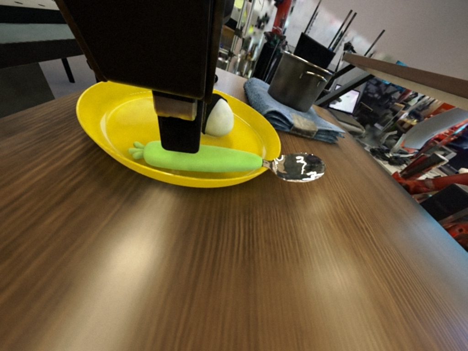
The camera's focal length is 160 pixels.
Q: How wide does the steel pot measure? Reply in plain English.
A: Best guess: 8.6 cm.
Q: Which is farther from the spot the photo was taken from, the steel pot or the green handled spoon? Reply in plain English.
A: Farther: the steel pot
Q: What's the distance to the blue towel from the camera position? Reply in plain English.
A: The depth is 23.8 cm.
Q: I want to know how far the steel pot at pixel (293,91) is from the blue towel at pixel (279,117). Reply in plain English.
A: Approximately 6.0 cm.
